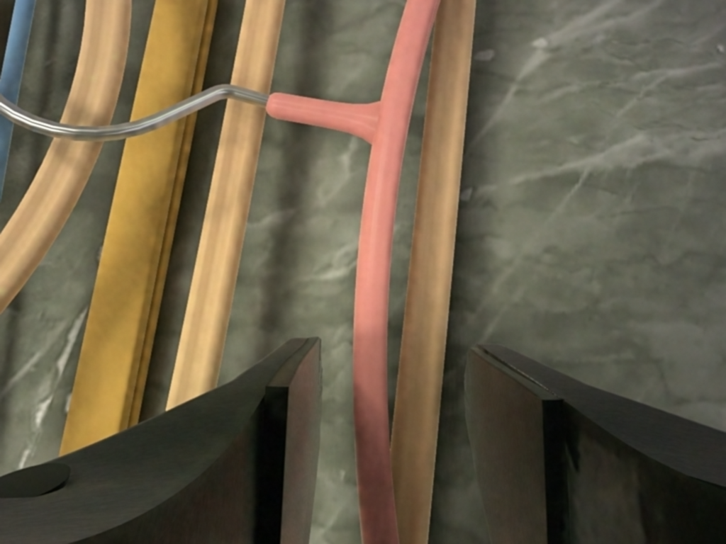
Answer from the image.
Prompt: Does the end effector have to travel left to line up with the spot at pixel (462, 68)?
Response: Nope.

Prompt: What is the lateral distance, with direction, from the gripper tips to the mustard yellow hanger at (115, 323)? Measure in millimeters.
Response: 62 millimeters to the left.

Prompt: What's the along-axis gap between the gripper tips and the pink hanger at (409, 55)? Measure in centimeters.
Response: 4.2 centimeters.

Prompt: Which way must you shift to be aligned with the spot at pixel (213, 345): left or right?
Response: Left.

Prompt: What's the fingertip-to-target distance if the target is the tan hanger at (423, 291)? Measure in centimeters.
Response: 1.4 centimeters.

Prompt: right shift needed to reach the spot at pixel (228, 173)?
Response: Nope.

